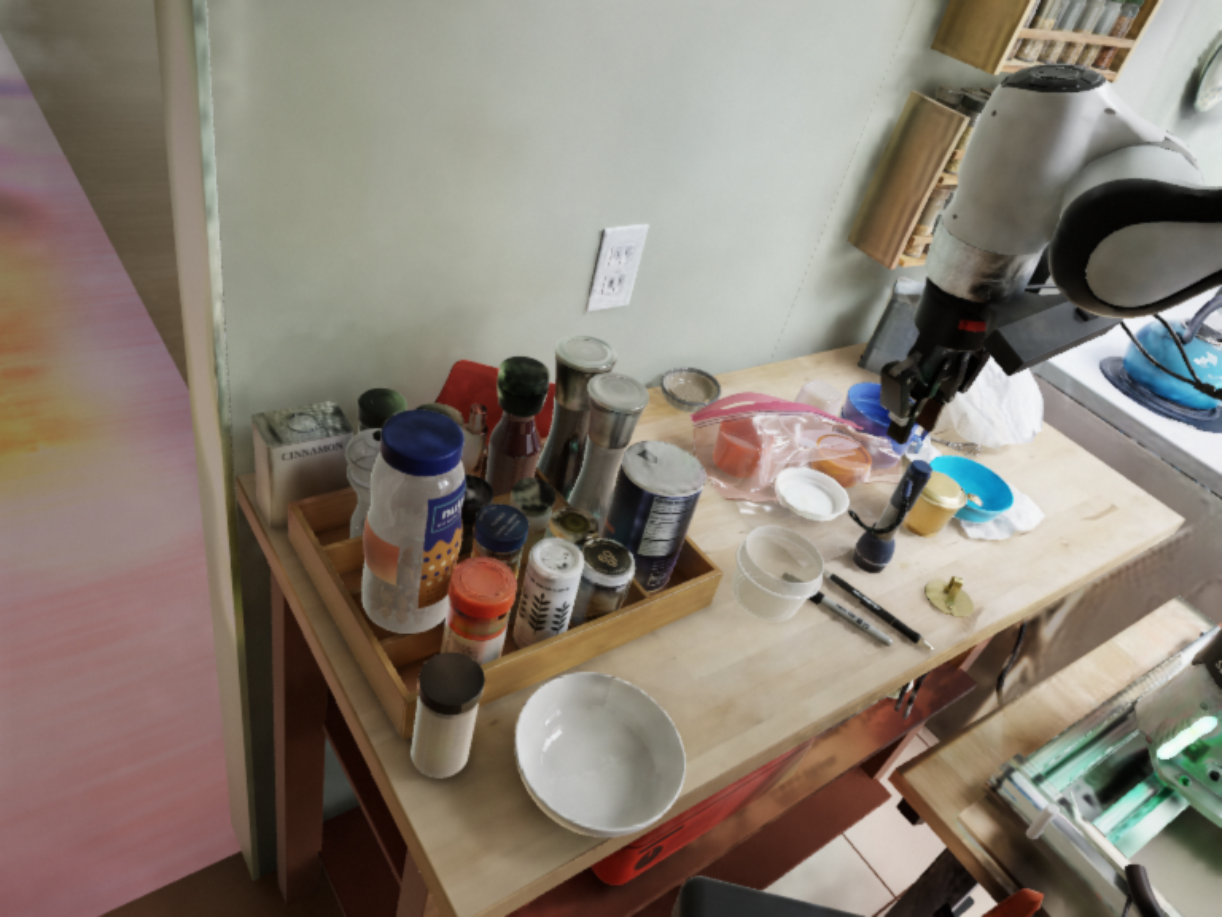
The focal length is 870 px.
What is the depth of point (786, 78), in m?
1.047
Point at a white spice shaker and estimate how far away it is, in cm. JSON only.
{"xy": [538, 615], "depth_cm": 78.8}
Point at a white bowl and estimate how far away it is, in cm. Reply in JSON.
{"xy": [570, 726], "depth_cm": 76.7}
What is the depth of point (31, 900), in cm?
137.7
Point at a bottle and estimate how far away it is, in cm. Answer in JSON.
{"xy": [404, 572], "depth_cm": 71.0}
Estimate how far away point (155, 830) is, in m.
1.500
